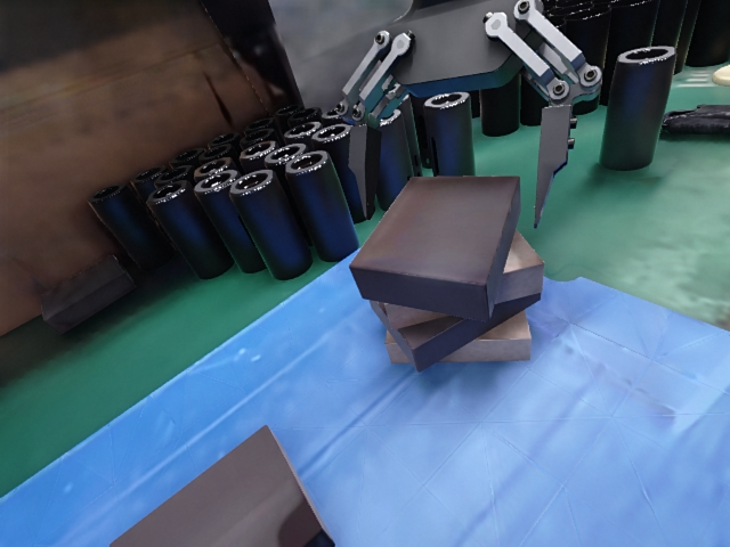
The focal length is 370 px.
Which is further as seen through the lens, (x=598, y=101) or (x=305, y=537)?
(x=598, y=101)

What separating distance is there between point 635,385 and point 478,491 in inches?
4.43

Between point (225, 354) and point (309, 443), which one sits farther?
point (225, 354)

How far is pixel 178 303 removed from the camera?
40.7 cm

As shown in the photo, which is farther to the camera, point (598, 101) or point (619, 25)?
point (598, 101)

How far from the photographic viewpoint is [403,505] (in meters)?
0.20

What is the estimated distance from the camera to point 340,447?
0.23 metres

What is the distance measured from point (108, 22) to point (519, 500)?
1.972ft

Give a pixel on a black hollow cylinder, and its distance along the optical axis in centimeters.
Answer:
(136, 231), 45.1 centimeters

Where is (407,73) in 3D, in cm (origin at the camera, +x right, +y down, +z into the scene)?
(2.5, -11.6, 21.3)

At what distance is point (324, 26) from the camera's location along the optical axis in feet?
1.97

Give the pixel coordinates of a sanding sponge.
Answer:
(469, 237)

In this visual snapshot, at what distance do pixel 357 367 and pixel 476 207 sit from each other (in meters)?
0.14

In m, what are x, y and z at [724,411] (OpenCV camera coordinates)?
(0.190, 0.073, 0.193)

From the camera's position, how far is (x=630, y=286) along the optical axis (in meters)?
0.27

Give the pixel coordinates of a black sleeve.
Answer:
(322,203)

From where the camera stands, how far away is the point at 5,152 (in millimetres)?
404

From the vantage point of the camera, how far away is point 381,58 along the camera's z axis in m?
0.22

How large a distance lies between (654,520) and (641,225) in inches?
9.56

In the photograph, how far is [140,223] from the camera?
0.45 metres
